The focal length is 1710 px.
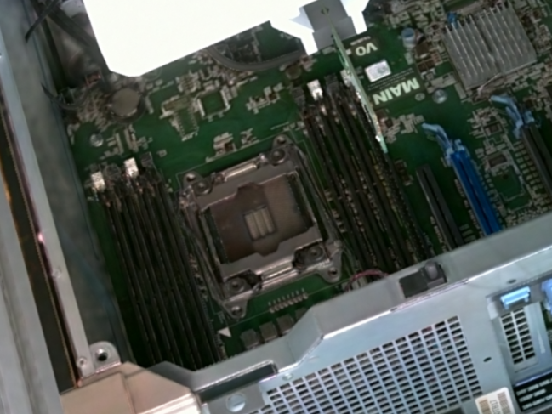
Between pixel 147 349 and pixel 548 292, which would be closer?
pixel 548 292

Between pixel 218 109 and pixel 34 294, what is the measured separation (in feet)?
0.826

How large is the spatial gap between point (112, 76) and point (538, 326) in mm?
334

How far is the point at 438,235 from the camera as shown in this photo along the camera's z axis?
36.53 inches

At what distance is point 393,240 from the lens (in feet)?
3.039

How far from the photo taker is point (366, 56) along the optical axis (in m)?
1.000

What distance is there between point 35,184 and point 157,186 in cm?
17.1

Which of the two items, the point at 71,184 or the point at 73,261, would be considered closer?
the point at 73,261

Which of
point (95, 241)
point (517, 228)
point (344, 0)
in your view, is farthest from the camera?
point (95, 241)

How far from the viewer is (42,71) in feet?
3.409

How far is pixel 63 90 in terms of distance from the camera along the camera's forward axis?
103.3 centimetres

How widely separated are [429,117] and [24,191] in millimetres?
256

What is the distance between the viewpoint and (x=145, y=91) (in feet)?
3.368

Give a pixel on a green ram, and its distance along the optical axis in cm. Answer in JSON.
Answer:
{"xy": [338, 45], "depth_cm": 80.0}

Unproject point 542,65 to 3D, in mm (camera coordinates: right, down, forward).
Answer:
(150, -80, 968)

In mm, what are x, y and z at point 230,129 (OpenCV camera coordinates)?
(-26, -45, 997)

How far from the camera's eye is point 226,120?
1001mm

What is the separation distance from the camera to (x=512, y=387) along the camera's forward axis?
2.882 ft
